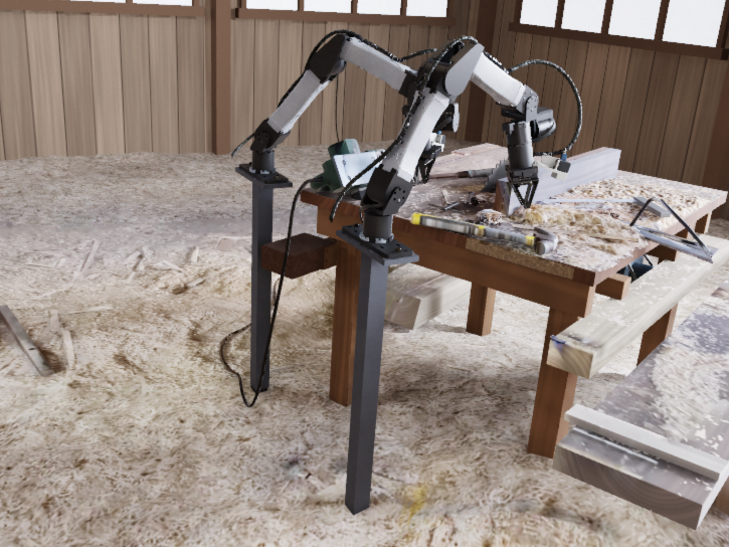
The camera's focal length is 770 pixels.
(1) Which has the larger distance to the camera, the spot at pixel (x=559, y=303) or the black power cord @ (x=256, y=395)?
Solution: the black power cord @ (x=256, y=395)
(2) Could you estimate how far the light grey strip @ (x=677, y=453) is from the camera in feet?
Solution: 3.9 ft
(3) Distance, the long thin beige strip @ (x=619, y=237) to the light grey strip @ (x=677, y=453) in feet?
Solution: 2.4 ft
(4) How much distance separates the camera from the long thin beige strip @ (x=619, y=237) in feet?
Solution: 6.0 ft
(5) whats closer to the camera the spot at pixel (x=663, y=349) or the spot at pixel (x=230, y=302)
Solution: the spot at pixel (x=663, y=349)
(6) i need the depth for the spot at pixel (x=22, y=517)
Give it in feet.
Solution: 6.3 ft
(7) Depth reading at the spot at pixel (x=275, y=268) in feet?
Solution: 6.9 ft
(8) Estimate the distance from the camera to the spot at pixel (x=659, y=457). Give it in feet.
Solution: 4.0 ft
